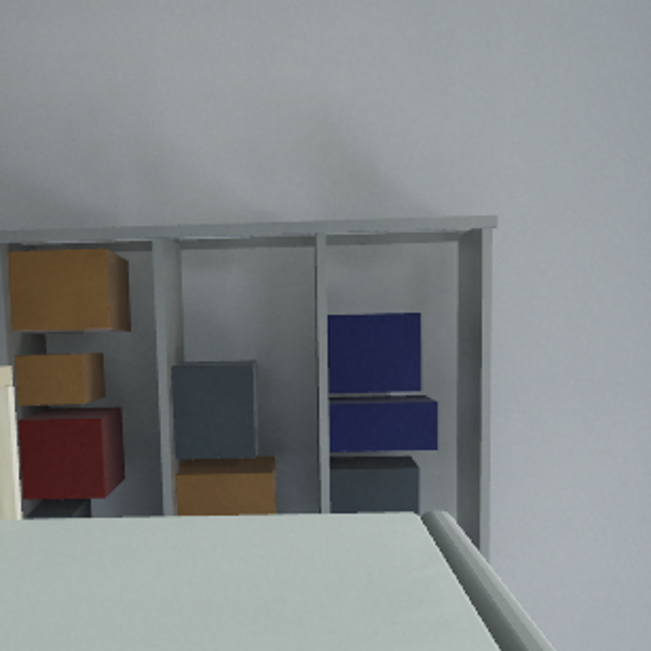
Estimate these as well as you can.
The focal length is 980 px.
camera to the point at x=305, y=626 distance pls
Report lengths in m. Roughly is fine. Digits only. 0.17
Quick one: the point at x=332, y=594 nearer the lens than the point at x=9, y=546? Yes.
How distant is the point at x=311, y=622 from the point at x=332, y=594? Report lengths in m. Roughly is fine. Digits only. 0.02
